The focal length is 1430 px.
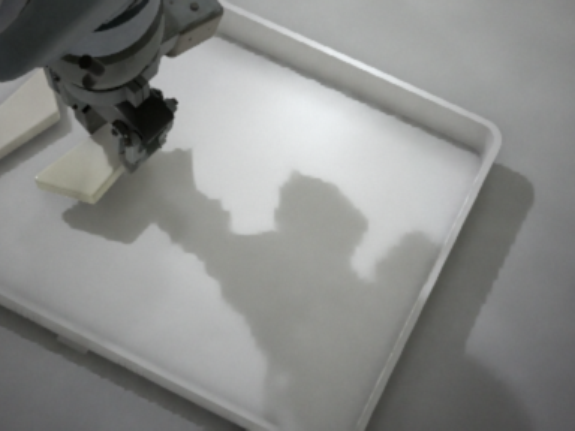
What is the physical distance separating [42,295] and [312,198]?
20.0cm

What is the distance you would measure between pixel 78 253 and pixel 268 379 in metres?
0.157

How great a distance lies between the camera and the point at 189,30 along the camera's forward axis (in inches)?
33.95

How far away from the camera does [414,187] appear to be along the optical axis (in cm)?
101.7

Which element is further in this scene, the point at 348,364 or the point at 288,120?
the point at 288,120

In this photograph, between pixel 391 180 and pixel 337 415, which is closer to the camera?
pixel 337 415

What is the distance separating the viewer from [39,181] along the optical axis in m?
0.958

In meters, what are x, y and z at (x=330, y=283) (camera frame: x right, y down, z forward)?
(0.029, 0.047, 0.988)

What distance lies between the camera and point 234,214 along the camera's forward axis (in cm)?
100.2

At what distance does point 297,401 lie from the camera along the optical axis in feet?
3.135

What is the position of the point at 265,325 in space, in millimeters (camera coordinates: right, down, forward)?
(-15, 75, 973)

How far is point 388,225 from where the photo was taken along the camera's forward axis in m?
1.006

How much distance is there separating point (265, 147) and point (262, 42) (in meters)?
0.078

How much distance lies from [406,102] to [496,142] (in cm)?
7.2

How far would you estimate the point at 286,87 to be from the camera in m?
1.039

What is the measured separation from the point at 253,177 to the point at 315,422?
7.12 inches

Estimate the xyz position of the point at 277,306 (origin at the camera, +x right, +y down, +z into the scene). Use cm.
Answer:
(-0.7, 6.2, 97.9)

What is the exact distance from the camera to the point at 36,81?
101.2cm

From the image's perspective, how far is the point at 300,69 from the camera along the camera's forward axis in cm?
104.5

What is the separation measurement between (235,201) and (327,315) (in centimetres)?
10.4
